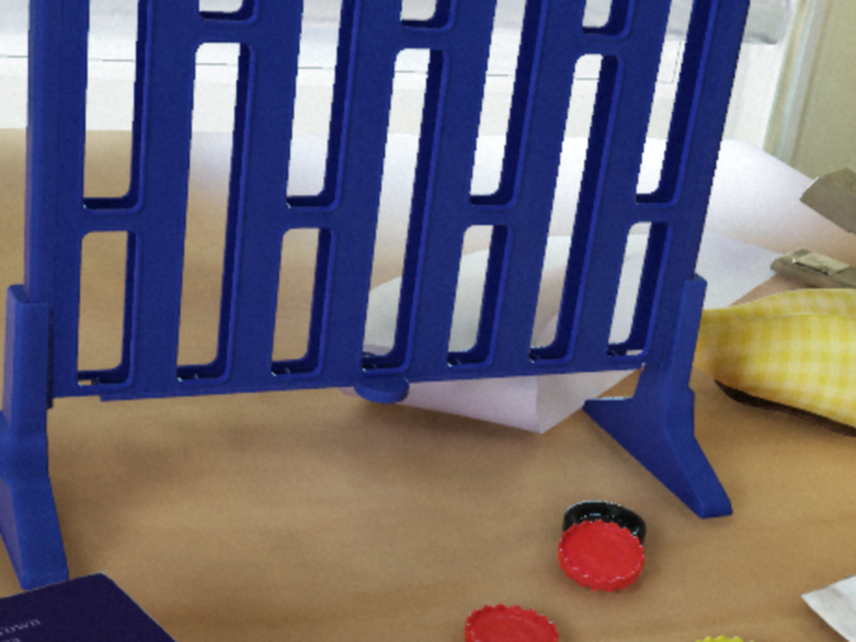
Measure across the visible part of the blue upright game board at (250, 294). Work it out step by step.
Actual size ≈ 26.8 cm
Edge pixels: (6, 294), (705, 294)
Size in pixels = 705 − 6 = 699 px
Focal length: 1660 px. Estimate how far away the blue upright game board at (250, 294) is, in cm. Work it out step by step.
Depth = focal length × actual size ÷ size in pixels = 1660 × 26.8 ÷ 699 = 63.6 cm
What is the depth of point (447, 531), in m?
0.619
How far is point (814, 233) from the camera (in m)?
1.022
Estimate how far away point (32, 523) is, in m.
0.556
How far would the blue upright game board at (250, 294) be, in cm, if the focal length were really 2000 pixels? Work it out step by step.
Depth = focal length × actual size ÷ size in pixels = 2000 × 26.8 ÷ 699 = 76.7 cm
